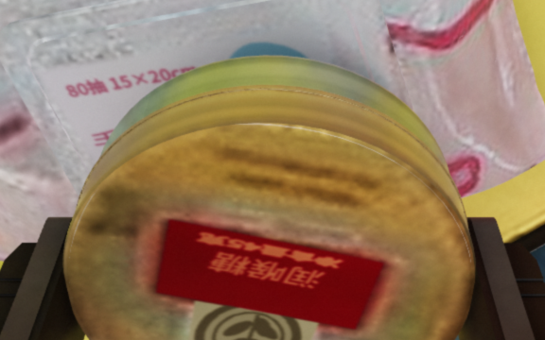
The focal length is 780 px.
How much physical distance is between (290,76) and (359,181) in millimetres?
23

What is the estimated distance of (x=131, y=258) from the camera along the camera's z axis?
144 millimetres

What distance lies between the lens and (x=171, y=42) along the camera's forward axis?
174 mm

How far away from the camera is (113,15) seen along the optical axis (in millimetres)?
172

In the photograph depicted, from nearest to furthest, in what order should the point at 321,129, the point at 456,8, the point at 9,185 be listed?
the point at 321,129 → the point at 456,8 → the point at 9,185

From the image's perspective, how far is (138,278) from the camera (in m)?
0.15

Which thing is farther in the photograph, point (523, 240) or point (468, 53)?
point (523, 240)

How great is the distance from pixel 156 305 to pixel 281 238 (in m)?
0.03

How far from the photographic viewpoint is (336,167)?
0.428 feet

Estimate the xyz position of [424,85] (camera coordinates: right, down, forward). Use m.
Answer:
(0.035, -0.020, 0.179)

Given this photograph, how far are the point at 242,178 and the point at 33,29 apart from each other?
0.237 ft

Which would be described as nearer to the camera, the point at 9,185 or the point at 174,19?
the point at 174,19

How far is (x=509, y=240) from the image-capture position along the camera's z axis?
0.24 metres

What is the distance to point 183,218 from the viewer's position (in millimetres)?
138

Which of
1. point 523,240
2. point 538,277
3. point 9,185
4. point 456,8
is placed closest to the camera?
point 538,277

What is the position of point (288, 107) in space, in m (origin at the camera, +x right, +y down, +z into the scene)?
(0.003, -0.010, 0.129)

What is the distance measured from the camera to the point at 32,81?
18.3cm

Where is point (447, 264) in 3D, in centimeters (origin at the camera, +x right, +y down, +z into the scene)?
(3.2, 1.8, 14.2)

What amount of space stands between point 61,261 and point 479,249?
3.12 inches

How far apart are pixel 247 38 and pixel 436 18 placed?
4.1 cm

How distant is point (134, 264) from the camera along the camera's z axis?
0.477ft
